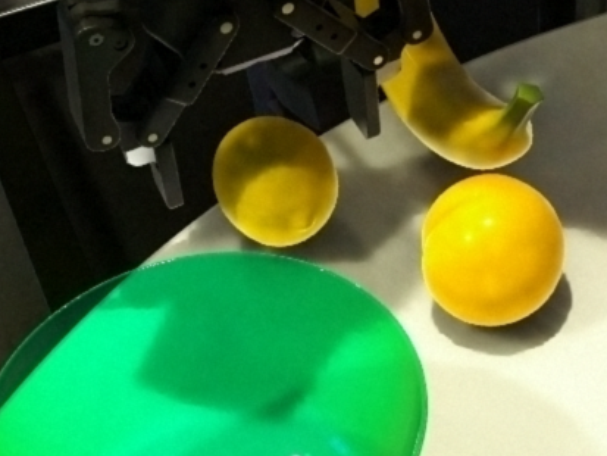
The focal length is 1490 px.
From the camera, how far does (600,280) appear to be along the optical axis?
0.629 m

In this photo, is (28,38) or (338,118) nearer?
(338,118)

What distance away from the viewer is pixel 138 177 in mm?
1824

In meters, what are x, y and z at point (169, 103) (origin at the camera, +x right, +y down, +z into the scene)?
(-0.053, -0.049, 0.592)

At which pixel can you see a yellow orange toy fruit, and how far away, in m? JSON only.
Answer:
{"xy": [519, 255], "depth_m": 0.583}

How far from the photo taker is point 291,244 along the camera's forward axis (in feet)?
2.134

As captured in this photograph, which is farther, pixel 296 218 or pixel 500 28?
pixel 500 28

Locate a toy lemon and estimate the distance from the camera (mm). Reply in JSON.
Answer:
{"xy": [268, 193], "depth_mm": 625}

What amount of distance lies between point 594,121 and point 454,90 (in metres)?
0.079

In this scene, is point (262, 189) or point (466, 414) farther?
point (262, 189)

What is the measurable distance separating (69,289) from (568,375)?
40.28 inches

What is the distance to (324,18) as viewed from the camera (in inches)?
23.21

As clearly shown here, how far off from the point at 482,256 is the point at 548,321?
0.175 feet

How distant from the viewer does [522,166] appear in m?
0.684

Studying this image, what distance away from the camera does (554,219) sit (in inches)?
23.55

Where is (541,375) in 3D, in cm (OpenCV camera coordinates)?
(9.5, 5.9, 59.6)

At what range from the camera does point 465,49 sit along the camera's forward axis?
6.355ft

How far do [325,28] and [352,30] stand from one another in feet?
0.042

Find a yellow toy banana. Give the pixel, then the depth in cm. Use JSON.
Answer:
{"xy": [425, 97], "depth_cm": 67.2}

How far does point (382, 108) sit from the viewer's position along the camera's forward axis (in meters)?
0.724
